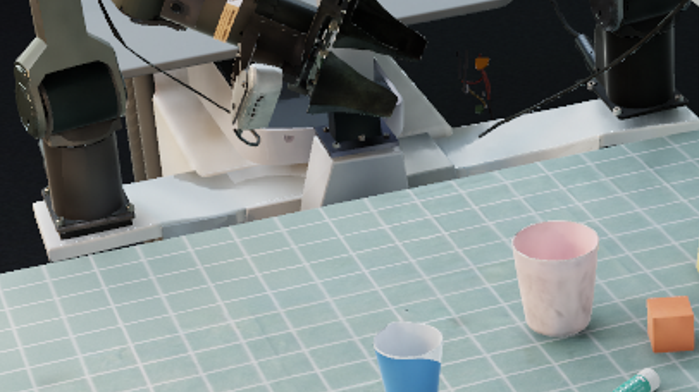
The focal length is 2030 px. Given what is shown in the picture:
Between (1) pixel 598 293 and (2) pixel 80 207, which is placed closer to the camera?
(1) pixel 598 293

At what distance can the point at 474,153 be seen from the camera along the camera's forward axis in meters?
2.282

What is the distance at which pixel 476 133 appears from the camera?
2.332 metres

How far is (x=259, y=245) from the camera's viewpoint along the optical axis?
1.979 meters

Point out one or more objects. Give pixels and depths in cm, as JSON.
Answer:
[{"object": "pink cup", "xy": [555, 269], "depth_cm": 172.8}, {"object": "orange block", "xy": [670, 337], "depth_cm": 172.8}]

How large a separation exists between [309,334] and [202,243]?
0.731ft

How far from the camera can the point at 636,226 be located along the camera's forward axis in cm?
194.9

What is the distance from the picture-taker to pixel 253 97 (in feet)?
5.288

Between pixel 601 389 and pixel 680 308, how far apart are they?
4.13 inches

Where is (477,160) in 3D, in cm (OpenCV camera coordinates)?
(14.2, -3.9, 225.7)

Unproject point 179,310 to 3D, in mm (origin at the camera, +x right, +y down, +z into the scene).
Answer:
(-157, 106, 1874)

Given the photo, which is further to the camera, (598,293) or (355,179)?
(355,179)

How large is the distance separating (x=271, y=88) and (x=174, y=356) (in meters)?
0.313

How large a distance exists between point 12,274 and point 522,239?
51.3 cm

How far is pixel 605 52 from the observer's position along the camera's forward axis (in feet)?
7.023

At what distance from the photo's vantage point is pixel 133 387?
5.759 feet

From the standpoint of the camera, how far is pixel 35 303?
75.14 inches

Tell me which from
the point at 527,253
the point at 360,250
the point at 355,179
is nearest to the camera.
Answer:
the point at 527,253
